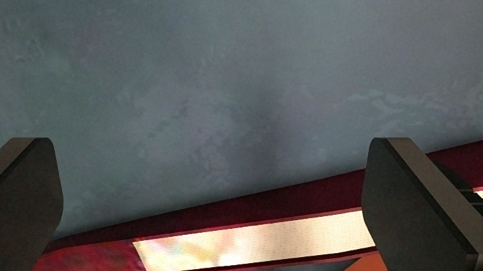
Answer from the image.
(1) How far ahead of the fingertips, along the approach axis, is the spot at pixel (345, 187)?
a: 4.4 centimeters b: 9.5 centimeters
Solution: b
(2) How much lateral travel brings the tool tip in line with the spot at pixel (89, 239)?
a: left: 7.2 centimeters b: right: 7.2 centimeters
Solution: a
(3) Compute the x-y correction (end-effector frame, no approach) needed to point the gripper at the spot at pixel (345, 187).
a: left: 6.4 centimeters, then down: 6.9 centimeters b: right: 6.4 centimeters, then up: 6.9 centimeters c: left: 6.4 centimeters, then up: 6.9 centimeters d: right: 6.4 centimeters, then down: 6.9 centimeters
Solution: d
(4) Need to align with the spot at pixel (198, 252): what's my horizontal and vertical correction?
a: left: 1.2 centimeters, then up: 10.3 centimeters b: left: 1.2 centimeters, then down: 10.3 centimeters
Solution: b
(5) Along the approach direction, how far is the spot at pixel (198, 252) past the fingertips?
a: 8.5 centimeters b: 4.9 centimeters c: 2.8 centimeters
Solution: a
(6) Depth reading at the spot at pixel (89, 239)?
a: 46.9 centimeters b: 22.2 centimeters
Solution: b
(7) How far should the fingers shift up or down, in the wrist frame, to be in line with the spot at pixel (89, 239)?
a: down: 10.4 centimeters b: up: 10.4 centimeters
Solution: a
